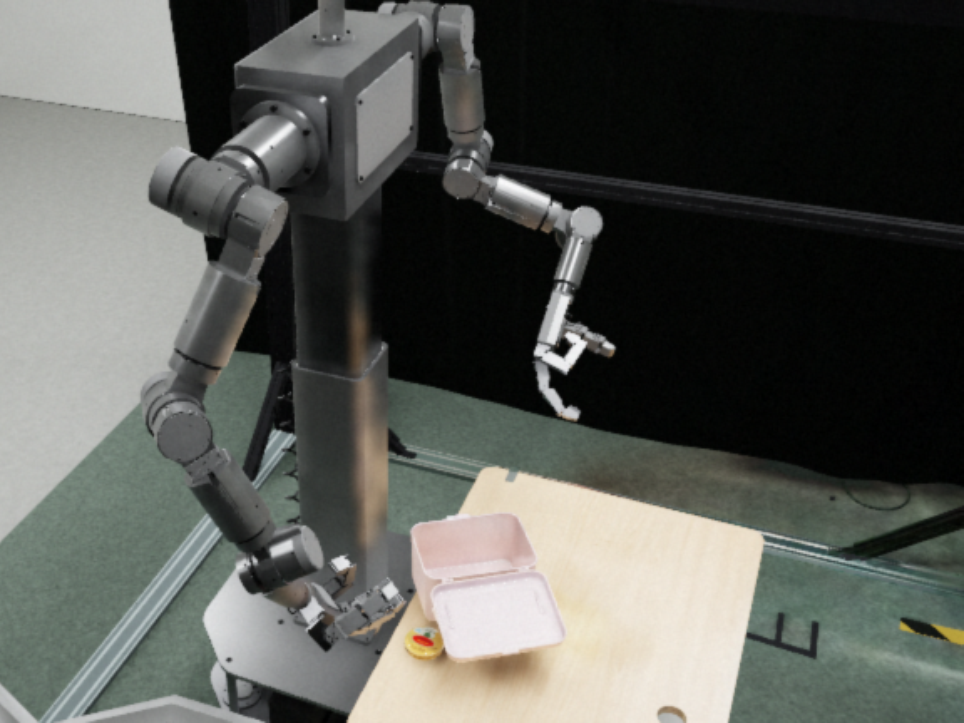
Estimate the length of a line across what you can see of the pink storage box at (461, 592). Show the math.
Actual span ≈ 22.3 cm
Edges: (421, 606), (535, 569)
Span in pixels = sqrt((535 - 421)^2 + (606 - 569)^2) = 120 px
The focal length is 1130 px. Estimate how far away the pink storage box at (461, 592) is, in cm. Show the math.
Distance from the camera = focal length * actual span / span in pixels = 1130 * 22.3 / 120 = 210.0 cm
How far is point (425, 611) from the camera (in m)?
2.131
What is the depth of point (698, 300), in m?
3.131
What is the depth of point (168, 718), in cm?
56.3
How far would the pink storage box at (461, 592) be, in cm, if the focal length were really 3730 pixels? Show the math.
Distance from the camera = focal length * actual span / span in pixels = 3730 * 22.3 / 120 = 693.2 cm
